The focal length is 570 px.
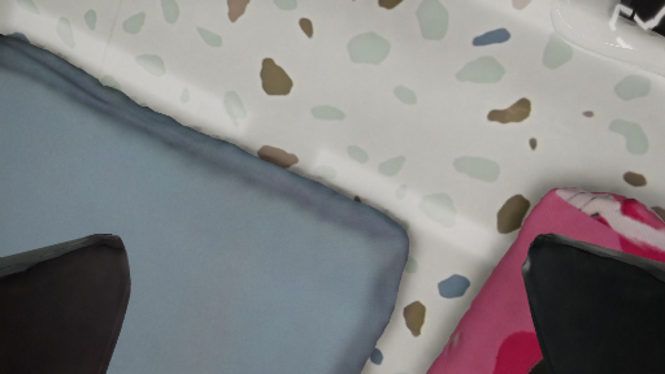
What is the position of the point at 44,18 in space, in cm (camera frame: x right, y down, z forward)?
(-14.6, -8.5, 28.8)

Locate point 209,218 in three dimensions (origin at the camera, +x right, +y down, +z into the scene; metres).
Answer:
(-0.062, 0.016, 0.288)

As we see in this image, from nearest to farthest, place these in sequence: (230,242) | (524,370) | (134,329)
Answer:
(524,370) < (230,242) < (134,329)

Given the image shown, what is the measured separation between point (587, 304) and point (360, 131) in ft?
0.634

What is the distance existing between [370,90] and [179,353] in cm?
17.7

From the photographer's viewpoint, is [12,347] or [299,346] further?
[299,346]

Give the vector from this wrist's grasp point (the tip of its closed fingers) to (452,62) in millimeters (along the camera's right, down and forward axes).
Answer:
(53, -61, 152)

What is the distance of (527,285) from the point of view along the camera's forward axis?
0.340 feet

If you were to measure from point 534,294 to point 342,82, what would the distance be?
0.590 ft

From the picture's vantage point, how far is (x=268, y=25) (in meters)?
0.265

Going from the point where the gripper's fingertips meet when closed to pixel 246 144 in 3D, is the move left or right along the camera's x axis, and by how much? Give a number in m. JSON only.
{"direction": "left", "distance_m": 0.043}

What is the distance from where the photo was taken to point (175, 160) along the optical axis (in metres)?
0.285

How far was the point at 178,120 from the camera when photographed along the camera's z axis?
287 mm

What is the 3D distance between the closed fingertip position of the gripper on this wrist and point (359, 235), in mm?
175

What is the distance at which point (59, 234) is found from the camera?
310 mm

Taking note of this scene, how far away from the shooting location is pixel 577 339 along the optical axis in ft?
0.278

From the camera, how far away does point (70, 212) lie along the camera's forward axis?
305 millimetres

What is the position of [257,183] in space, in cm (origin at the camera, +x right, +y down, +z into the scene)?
(-3.7, -0.2, 27.8)

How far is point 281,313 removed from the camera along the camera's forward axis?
292 mm

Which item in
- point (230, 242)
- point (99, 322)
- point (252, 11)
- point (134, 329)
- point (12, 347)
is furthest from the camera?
point (134, 329)

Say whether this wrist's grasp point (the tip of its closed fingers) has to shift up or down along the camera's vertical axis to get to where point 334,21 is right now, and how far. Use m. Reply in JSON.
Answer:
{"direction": "up", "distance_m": 0.081}

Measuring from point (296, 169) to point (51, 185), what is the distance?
0.135 metres

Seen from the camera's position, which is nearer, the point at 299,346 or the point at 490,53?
the point at 490,53

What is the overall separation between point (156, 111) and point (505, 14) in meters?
0.173

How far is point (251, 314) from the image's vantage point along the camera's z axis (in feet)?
0.972

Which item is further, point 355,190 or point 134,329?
point 134,329

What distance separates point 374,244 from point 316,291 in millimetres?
40
